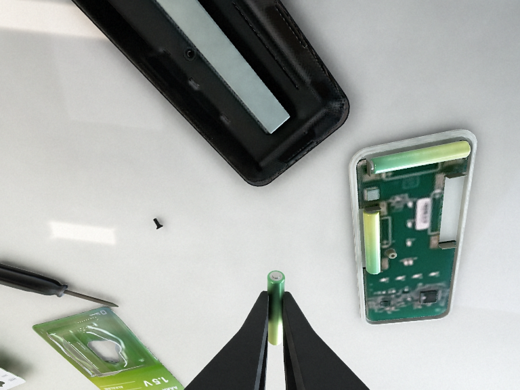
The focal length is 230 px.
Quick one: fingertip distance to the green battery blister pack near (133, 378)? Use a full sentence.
Measured at the fingertips, my distance to the green battery blister pack near (133, 378) is 19.5 cm.
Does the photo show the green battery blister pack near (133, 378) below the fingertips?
Yes.
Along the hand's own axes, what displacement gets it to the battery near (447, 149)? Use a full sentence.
My fingers reach the battery near (447, 149) once I move 7.5 cm to the right, 6.9 cm up and 2.2 cm forward.
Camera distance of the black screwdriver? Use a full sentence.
The distance from the camera to the black screwdriver is 15.8 cm.
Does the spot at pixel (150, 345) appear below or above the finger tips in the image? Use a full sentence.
The spot at pixel (150, 345) appears below the finger tips in the image.
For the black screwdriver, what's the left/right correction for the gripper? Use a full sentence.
Taken left-right from the claw, the black screwdriver is located 16.7 cm to the left.
